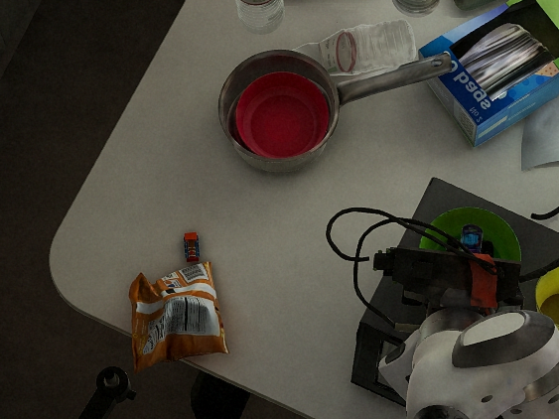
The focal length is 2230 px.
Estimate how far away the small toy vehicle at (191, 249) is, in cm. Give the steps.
True size ≈ 3.8 cm
Edges: (191, 232), (191, 261)
Apparent size = 261 − 232 = 29 px
Depth = focal length × true size ÷ apparent size = 2230 × 3.8 ÷ 29 = 292.2 cm
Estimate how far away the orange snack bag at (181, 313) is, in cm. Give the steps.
True size ≈ 11.2 cm
Edges: (132, 324), (219, 306)
Apparent size = √((219 − 132)² + (324 − 306)²) = 89 px
Depth = focal length × true size ÷ apparent size = 2230 × 11.2 ÷ 89 = 280.6 cm
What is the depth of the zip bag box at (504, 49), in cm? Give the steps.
True size ≈ 14.3 cm
Edges: (482, 14), (540, 107)
Apparent size = √((540 − 482)² + (107 − 14)²) = 110 px
Depth = focal length × true size ÷ apparent size = 2230 × 14.3 ÷ 110 = 289.9 cm
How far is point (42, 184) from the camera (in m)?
3.665
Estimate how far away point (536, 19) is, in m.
2.955
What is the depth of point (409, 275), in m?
2.392
